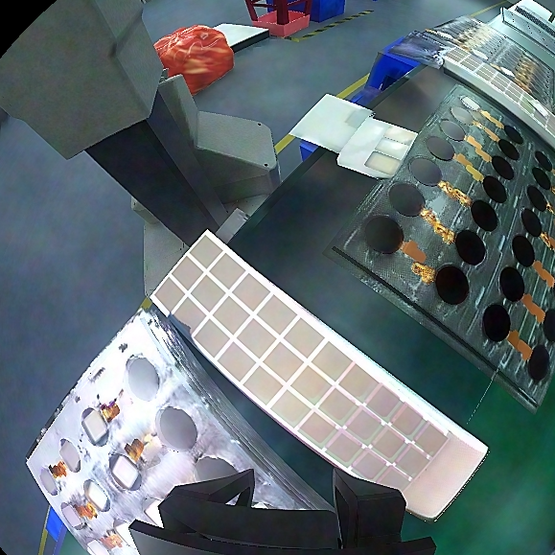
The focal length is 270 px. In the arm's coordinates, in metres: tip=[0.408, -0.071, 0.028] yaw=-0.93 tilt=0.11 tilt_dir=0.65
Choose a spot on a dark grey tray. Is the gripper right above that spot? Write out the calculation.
Dark grey tray: pixel (353, 245)
Spot straight below the gripper: (298, 437)
Offset right in the image ~ 0.052 m
Offset up in the image ~ 0.187 m
Image right, in the arm's axes = (cos(yaw), sin(yaw)) = (cos(-0.93), sin(-0.93)) = (0.598, -0.802)
Image up, in the arm's axes = (-sin(yaw), cos(yaw)) = (0.802, 0.598)
Move = offset right * image right + offset up * image up = 0.052 * (0.598, -0.802) + 0.187 * (0.802, 0.598) = (0.181, 0.070) m
Target = tip + move = (0.408, -0.071) + (0.181, 0.070) = (0.589, -0.001) m
Length of the move = sqrt(0.181**2 + 0.070**2) = 0.194 m
Lined up (within 0.02 m)? 0.194 >= 0.02, so no
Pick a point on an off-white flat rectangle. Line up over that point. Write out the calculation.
Off-white flat rectangle: pixel (332, 116)
Spot straight below the gripper: (298, 437)
Offset right in the image ~ 0.036 m
Offset up in the image ~ 0.354 m
Image right, in the arm's axes = (cos(yaw), sin(yaw)) = (cos(-0.93), sin(-0.93)) = (0.598, -0.802)
Image up, in the arm's axes = (-sin(yaw), cos(yaw)) = (0.802, 0.598)
Move = offset right * image right + offset up * image up = 0.036 * (0.598, -0.802) + 0.354 * (0.802, 0.598) = (0.305, 0.183) m
Target = tip + move = (0.408, -0.071) + (0.305, 0.183) = (0.713, 0.112) m
Length of the move = sqrt(0.305**2 + 0.183**2) = 0.356 m
Lined up already (within 0.02 m)? 0.356 >= 0.02, so no
